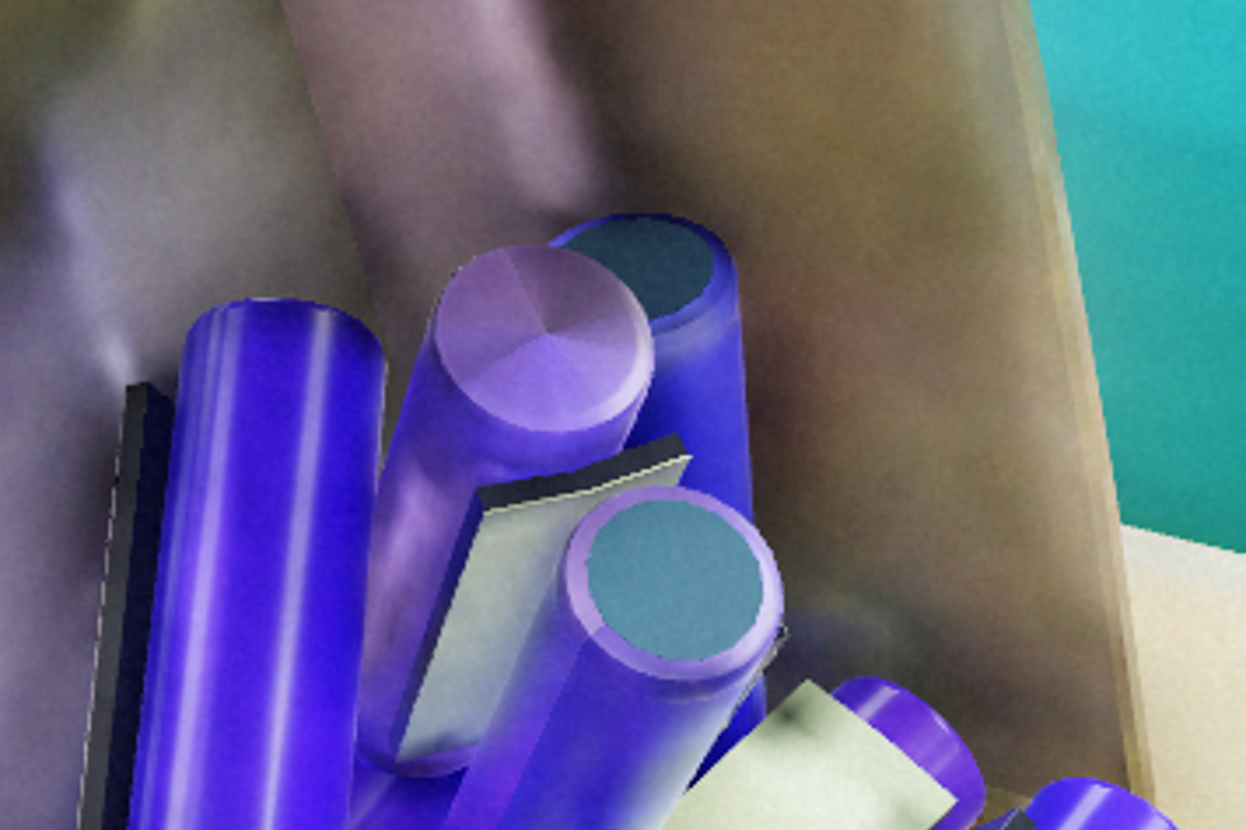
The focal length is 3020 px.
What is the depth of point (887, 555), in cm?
28.7
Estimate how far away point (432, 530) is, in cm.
25.7
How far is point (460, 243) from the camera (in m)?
0.29
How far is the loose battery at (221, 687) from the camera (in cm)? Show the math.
Physical size ≈ 2.3 cm
Edge pixels: (94, 676), (356, 699)
Size in the image = √((356 - 94)² + (699 - 676)²) = 263 px
Depth = focal length · physical size / size in the image = 3020 · 2.3 / 263 = 26.4 cm
